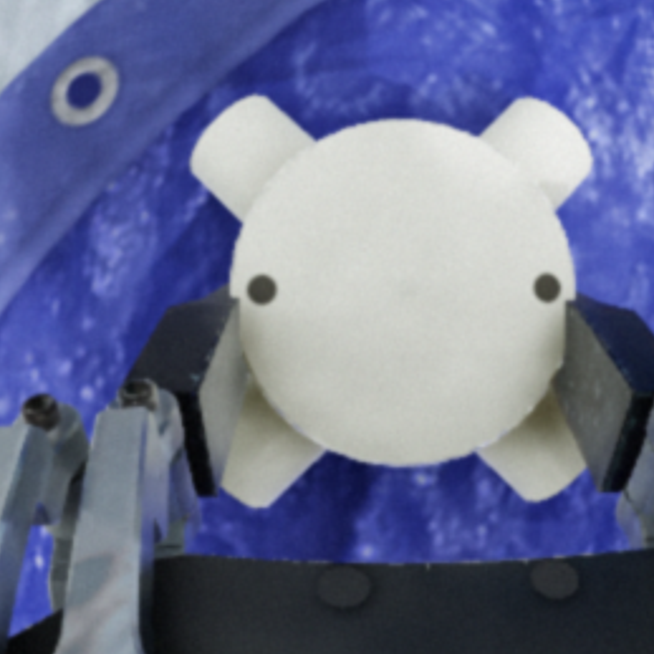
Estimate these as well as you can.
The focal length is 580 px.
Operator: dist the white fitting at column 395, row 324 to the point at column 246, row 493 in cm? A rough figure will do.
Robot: Straight line: 5 cm.
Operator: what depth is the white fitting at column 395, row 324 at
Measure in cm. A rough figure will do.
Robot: That's 11 cm.
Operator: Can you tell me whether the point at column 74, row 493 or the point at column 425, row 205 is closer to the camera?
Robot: The point at column 74, row 493 is closer.
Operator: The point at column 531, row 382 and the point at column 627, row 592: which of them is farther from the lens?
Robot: The point at column 531, row 382, by depth.
